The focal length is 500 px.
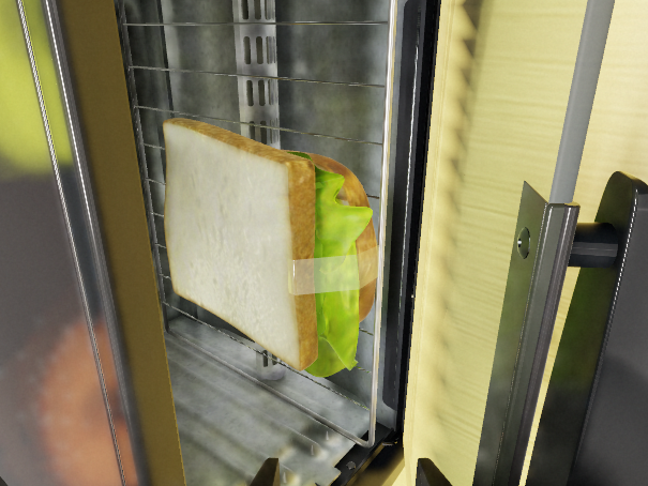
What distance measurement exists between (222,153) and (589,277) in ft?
0.613

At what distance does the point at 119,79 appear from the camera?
0.391 ft

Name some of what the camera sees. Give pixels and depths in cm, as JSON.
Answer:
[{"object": "sandwich", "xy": [310, 255], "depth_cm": 23.4}]

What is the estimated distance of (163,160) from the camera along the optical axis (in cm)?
38.3

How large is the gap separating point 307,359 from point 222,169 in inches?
4.09

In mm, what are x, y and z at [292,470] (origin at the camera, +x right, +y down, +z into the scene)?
(-18, 129, 284)

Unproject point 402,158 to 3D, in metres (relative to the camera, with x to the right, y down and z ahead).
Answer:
(0.039, -0.042, 0.252)

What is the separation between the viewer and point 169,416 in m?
0.159

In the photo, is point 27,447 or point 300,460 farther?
point 300,460

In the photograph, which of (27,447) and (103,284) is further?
(27,447)

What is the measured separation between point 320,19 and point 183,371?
9.89 inches

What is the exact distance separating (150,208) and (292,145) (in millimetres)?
128

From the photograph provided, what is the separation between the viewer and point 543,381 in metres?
0.286

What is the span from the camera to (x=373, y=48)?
0.251 meters

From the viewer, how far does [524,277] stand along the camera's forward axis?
9.3 centimetres

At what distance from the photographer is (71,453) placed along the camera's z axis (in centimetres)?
18.9

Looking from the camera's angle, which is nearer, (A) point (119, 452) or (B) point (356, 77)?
(A) point (119, 452)

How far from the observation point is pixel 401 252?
27.1 cm
